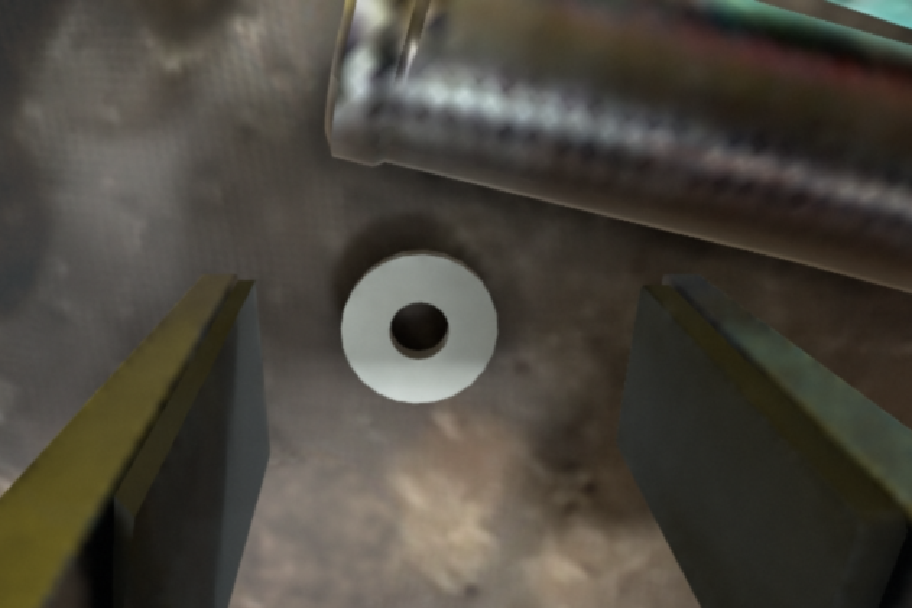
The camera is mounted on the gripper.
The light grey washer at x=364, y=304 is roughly 1.0 inches across.
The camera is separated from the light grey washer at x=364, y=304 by 4.4 inches.
